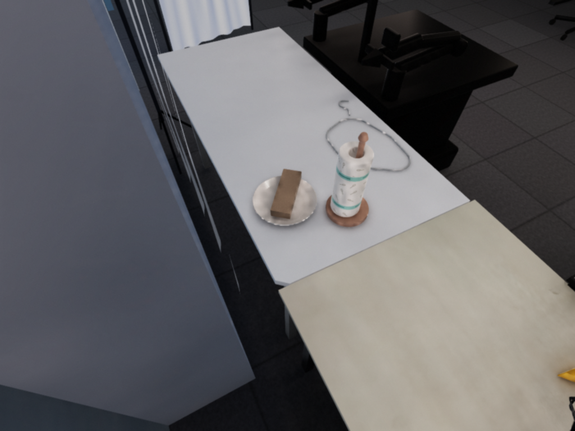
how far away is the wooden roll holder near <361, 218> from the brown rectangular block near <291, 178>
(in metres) It's about 0.25 metres.
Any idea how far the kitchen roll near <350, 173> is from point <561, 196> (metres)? They're about 1.98 metres apart.
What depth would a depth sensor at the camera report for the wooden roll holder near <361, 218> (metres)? About 0.96 metres from the camera.
